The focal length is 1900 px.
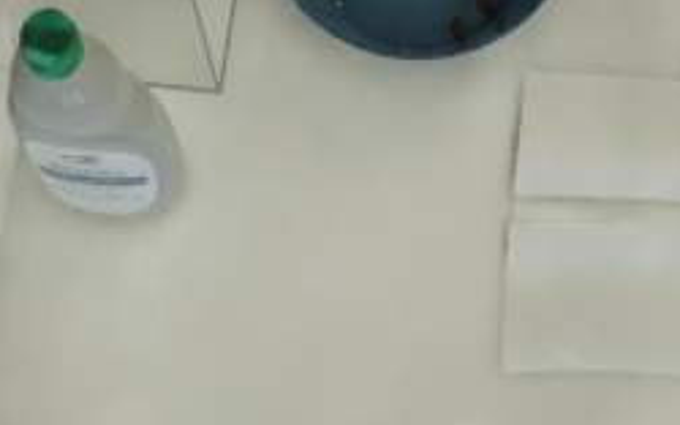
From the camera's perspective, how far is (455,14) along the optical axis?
1134 millimetres

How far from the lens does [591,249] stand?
1.091 meters

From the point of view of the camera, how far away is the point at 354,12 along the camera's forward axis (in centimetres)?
113.7

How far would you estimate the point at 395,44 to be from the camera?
1130 mm

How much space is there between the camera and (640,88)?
111.8 centimetres

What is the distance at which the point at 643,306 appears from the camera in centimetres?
108.3

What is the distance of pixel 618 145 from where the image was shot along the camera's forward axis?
1.104m

